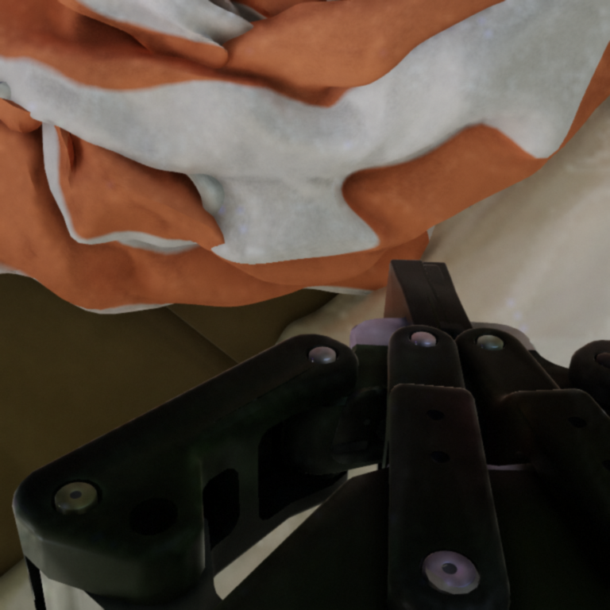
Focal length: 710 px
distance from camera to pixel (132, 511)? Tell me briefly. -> The z-distance from the camera to pixel (132, 511) is 84 mm.
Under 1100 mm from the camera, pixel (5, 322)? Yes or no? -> Yes
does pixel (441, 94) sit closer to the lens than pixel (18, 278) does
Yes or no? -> Yes
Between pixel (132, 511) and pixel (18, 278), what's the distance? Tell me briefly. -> The real-world distance between pixel (132, 511) and pixel (18, 278) is approximately 542 mm.
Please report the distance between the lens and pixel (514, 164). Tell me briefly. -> Seen from the camera, pixel (514, 164) lies at a depth of 413 mm.
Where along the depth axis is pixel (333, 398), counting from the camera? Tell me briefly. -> Pixel (333, 398) appears at a camera distance of 115 mm.
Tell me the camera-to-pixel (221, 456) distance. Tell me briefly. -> Pixel (221, 456) appears at a camera distance of 100 mm.
